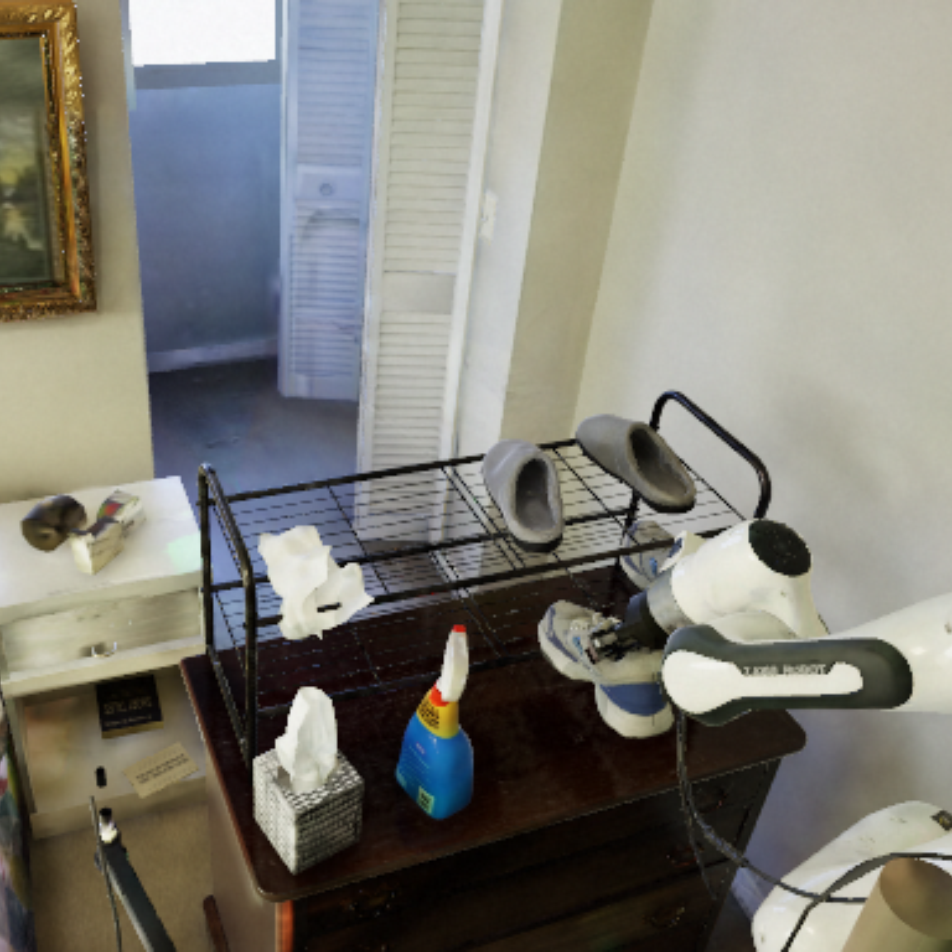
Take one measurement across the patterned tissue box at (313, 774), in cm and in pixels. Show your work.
Actual size ≈ 14.6 cm
Opposite edges: (255, 797), (348, 761)
Size in pixels = √((348 - 255)² + (797 - 761)²) = 100 px
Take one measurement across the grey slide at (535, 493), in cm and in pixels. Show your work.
Actual size ≈ 10.2 cm
Opposite edges: (493, 504), (560, 487)
Size in pixels = √((560 - 493)² + (504 - 487)²) = 69 px
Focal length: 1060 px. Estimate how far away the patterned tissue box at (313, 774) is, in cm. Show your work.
Distance from the camera = focal length × actual size / size in pixels = 1060 × 14.6 / 100 = 154.8 cm
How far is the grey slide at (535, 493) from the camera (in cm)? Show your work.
Distance from the camera = focal length × actual size / size in pixels = 1060 × 10.2 / 69 = 156.7 cm
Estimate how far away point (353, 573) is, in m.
1.454
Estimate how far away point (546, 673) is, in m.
1.797
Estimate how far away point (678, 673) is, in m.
1.051
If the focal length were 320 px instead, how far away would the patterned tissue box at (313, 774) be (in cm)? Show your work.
Distance from the camera = focal length × actual size / size in pixels = 320 × 14.6 / 100 = 46.7 cm
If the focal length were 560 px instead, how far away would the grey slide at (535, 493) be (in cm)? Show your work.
Distance from the camera = focal length × actual size / size in pixels = 560 × 10.2 / 69 = 82.8 cm
